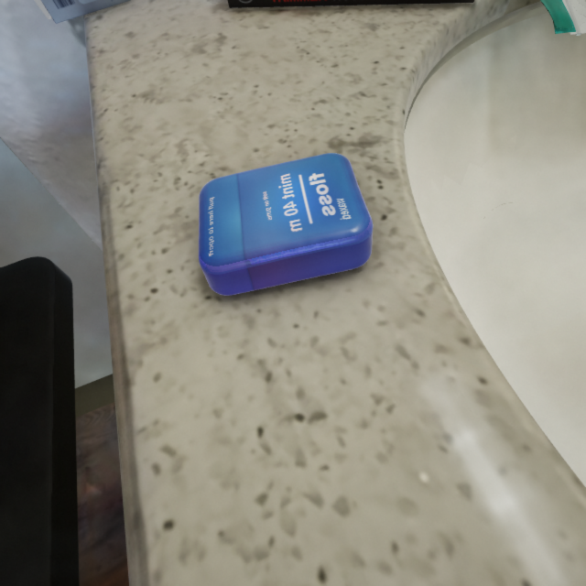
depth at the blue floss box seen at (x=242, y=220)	4.3 inches
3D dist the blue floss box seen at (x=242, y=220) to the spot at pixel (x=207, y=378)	1.8 inches
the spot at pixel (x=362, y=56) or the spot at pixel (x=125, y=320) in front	the spot at pixel (x=125, y=320)
